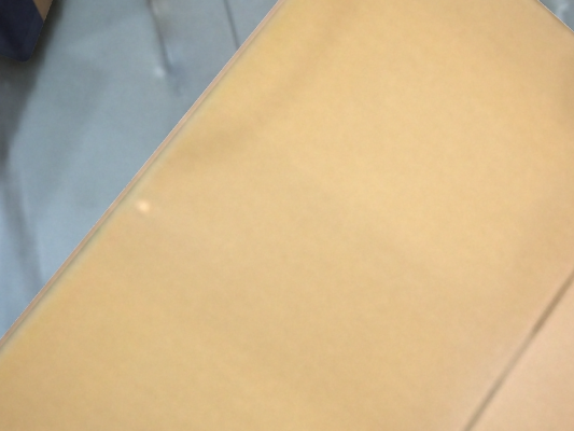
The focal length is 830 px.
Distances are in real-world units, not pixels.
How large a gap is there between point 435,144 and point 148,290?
0.128 metres

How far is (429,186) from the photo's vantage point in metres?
0.334

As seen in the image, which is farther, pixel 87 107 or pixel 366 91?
pixel 87 107

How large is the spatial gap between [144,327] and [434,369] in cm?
11.5

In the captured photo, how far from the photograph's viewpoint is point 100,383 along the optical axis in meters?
0.311

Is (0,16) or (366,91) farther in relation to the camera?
(0,16)

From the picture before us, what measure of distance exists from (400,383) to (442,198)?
7.5 centimetres

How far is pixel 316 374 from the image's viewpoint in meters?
0.323

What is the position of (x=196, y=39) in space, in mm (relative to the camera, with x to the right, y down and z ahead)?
(-70, -136, 643)

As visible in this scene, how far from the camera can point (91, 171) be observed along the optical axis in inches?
24.64

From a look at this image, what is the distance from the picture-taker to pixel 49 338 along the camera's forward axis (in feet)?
1.014

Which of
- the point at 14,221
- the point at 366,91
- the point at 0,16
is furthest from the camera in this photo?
the point at 14,221

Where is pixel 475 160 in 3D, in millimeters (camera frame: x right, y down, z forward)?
(77, -23, 338)

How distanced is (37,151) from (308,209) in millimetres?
356

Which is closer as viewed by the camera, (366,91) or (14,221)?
(366,91)

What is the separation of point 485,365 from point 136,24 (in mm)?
416

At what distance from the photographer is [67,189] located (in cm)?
62.3

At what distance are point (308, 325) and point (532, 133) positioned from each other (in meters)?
0.122

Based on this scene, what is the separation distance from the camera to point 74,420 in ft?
1.012

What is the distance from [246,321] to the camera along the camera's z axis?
32.0 centimetres

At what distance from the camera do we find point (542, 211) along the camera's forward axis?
341 mm

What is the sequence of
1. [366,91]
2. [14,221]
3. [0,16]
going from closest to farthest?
[366,91] < [0,16] < [14,221]

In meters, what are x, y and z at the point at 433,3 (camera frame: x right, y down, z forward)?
(0.060, -0.087, 0.339)
